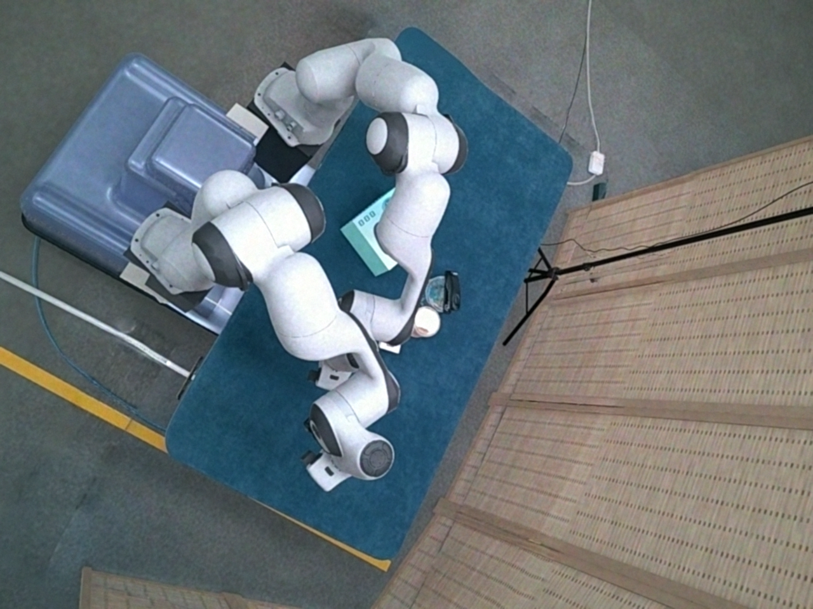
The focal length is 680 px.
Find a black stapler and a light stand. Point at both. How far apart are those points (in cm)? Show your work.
Black stapler: at (448, 307), depth: about 186.6 cm
Light stand: at (554, 274), depth: about 260.5 cm
Difference across the image: about 47.4 cm
Depth difference = 260.5 - 186.6 = 73.9 cm
Straight-line distance = sqrt(difference across the image^2 + depth difference^2) = sqrt(47.4^2 + 73.9^2) = 87.8 cm
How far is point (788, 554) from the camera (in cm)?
146.0
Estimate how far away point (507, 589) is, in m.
2.042
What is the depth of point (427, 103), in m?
1.320
